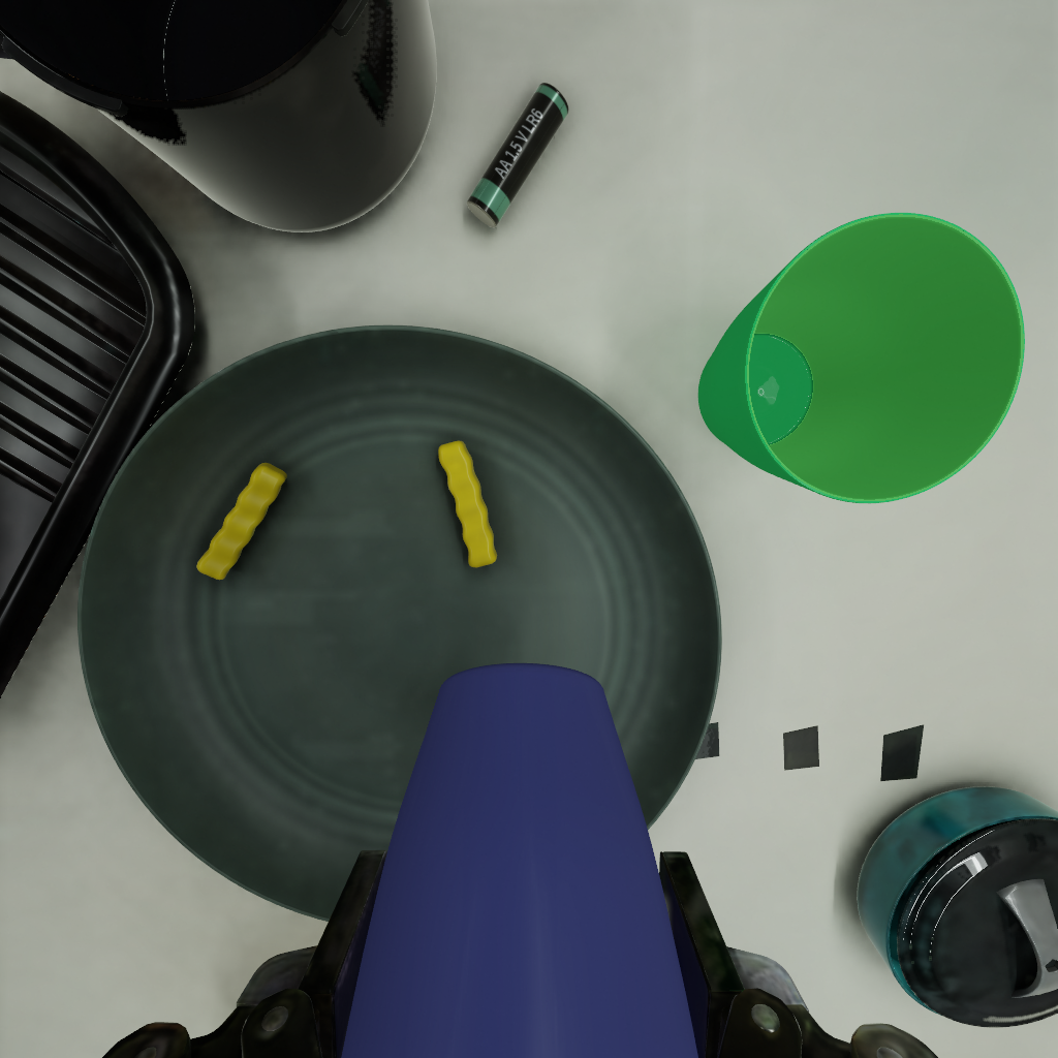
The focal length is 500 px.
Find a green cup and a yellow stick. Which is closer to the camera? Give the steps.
Green cup: at (913, 325), depth: about 16.7 cm
Yellow stick: at (227, 543), depth: about 20.5 cm
Comparison: 16.7 < 20.5
Closer to the camera: green cup
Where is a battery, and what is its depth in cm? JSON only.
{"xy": [503, 187], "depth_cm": 19.0}
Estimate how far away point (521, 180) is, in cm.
19.3
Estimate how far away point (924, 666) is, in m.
0.241
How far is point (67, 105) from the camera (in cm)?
19.6
